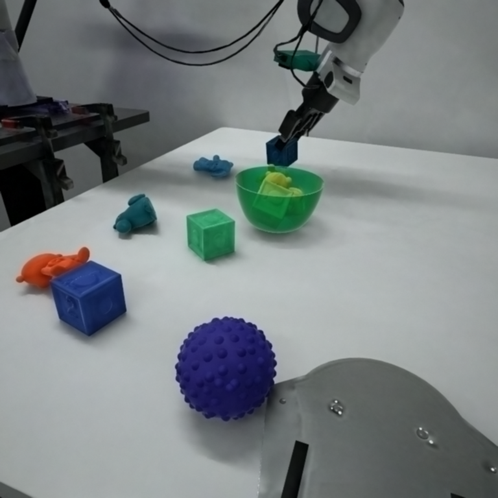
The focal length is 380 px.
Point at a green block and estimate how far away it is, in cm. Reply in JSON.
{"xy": [216, 229], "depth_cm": 54.7}
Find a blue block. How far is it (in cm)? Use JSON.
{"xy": [86, 288], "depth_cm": 40.4}
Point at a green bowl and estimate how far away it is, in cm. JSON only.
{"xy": [255, 204], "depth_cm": 59.1}
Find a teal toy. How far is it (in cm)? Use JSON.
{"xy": [141, 211], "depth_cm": 61.5}
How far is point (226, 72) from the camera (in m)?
1.279
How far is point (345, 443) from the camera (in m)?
0.293
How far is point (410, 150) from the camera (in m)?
1.173
